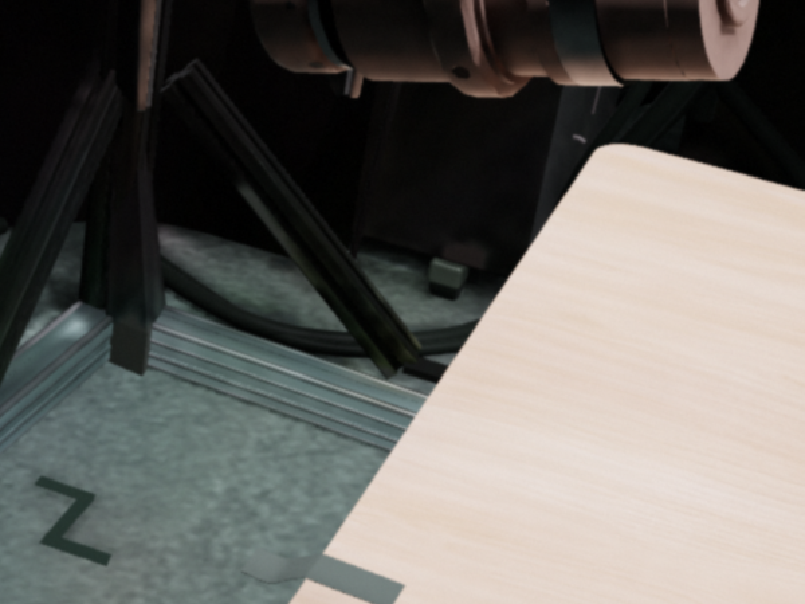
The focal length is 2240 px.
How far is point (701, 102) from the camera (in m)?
2.644
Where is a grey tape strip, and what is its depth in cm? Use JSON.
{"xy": [352, 580], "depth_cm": 91.9}
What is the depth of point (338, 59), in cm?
66.3
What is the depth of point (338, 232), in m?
2.519
